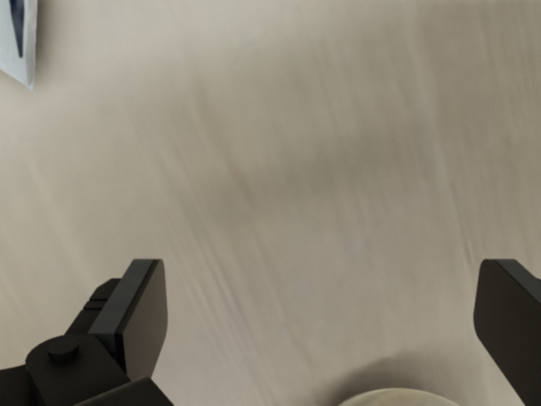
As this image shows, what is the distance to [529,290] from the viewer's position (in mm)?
110

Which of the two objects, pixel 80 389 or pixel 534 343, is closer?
pixel 80 389

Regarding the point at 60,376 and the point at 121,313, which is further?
the point at 121,313

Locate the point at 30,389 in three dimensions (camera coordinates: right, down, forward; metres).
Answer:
(-0.039, 0.031, 0.084)

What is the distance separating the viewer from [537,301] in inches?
4.16

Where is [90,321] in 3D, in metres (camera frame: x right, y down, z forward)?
(-0.037, 0.024, 0.106)

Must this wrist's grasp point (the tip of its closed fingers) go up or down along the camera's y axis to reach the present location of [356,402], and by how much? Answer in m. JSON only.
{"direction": "down", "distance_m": 0.075}

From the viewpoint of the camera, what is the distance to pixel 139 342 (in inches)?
4.17

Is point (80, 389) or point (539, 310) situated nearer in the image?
point (80, 389)

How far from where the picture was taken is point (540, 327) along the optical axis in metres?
0.102

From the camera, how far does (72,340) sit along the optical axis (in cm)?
8.8

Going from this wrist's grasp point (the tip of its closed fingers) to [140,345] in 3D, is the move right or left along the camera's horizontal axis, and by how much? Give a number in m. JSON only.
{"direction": "left", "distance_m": 0.040}

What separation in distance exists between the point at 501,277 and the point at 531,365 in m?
0.021

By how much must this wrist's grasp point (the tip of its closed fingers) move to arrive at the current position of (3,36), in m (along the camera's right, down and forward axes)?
(-0.111, -0.083, 0.049)

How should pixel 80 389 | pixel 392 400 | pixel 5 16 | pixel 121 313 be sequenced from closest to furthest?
1. pixel 80 389
2. pixel 121 313
3. pixel 5 16
4. pixel 392 400

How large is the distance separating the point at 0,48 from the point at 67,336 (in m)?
0.139

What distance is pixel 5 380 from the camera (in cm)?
8.7

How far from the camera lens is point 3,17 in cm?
18.4

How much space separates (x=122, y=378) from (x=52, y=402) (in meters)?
0.010

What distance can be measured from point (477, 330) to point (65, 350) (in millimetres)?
100

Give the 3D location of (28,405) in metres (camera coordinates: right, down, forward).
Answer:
(-0.039, 0.032, 0.081)

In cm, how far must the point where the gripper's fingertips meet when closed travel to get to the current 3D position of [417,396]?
13.9

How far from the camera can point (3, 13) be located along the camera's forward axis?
0.184 metres

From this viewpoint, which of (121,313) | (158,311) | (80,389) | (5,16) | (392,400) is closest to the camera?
(80,389)

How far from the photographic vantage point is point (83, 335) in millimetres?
92
